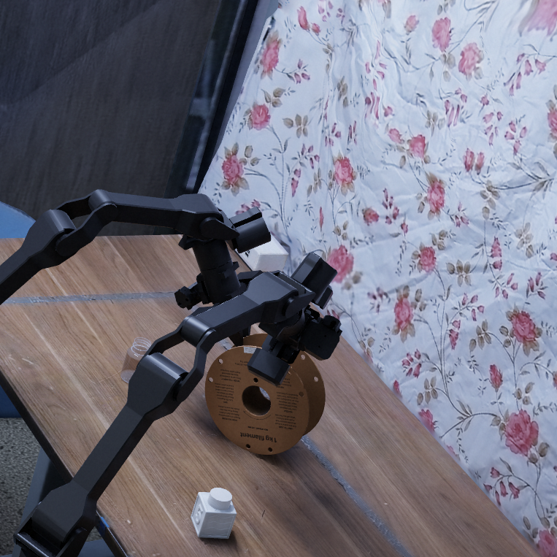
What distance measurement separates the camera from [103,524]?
327.1 cm

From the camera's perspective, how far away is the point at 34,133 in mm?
5320

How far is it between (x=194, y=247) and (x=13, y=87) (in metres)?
1.851

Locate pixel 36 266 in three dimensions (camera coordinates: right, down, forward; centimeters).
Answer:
(-39.2, -1.9, 335.8)

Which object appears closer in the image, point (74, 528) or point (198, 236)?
point (74, 528)

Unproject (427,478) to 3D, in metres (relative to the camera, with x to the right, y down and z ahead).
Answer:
(0.262, 0.352, 3.642)

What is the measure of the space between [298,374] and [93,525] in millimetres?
609

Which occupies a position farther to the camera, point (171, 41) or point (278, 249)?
point (171, 41)

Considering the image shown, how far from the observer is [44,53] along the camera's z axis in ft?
17.063

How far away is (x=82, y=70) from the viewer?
528.6 centimetres

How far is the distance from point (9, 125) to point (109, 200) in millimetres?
1980

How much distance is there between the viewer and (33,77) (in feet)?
17.142

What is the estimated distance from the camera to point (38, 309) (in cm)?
377.2

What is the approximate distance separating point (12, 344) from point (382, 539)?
74.5 centimetres

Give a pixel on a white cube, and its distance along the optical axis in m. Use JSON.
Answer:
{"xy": [206, 517], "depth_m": 3.285}

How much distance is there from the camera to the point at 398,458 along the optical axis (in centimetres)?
367.2

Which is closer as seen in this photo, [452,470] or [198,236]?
[198,236]

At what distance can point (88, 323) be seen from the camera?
377.8 centimetres
